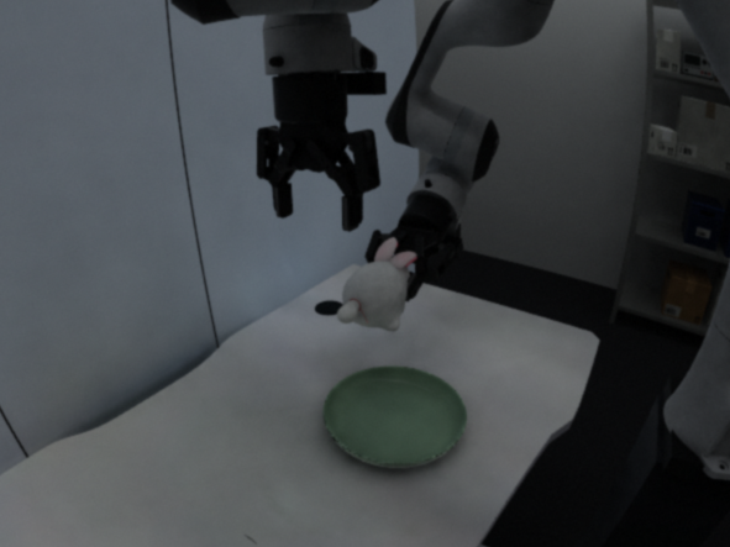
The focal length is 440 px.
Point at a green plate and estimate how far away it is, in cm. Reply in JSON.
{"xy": [413, 408], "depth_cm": 62.4}
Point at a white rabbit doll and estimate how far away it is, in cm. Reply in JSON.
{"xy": [382, 303], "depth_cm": 55.7}
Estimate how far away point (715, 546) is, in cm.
86.2
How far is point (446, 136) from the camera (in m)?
0.613
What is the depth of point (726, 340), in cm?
32.5
